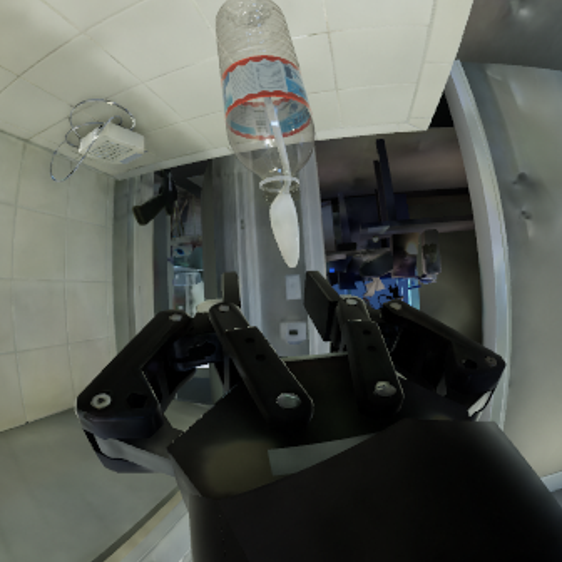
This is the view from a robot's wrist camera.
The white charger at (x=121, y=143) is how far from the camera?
It's about 38.7 centimetres away.

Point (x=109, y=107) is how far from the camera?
It's about 34.1 centimetres away.

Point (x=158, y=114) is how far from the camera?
It's about 38.4 centimetres away.

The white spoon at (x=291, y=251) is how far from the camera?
It's about 20.2 centimetres away.

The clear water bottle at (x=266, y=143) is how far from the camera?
It's about 18.6 centimetres away.

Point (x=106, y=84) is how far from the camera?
It's about 29.0 centimetres away.

